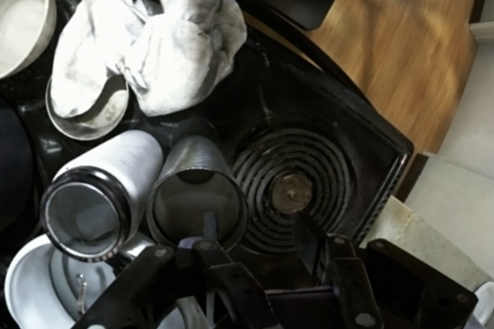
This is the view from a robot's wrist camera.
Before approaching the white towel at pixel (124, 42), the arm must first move 11.8 centimeters to the left and 14.0 centimeters up.
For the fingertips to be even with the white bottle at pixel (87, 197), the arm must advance 11.1 centimeters.
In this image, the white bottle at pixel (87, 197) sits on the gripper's left.
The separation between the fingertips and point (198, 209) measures 15.3 centimeters.
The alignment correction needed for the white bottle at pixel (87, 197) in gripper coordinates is 14.6 centimeters to the left and 2.0 centimeters down.
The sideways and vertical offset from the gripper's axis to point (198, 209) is 3.5 centimeters to the left and 4.7 centimeters down.
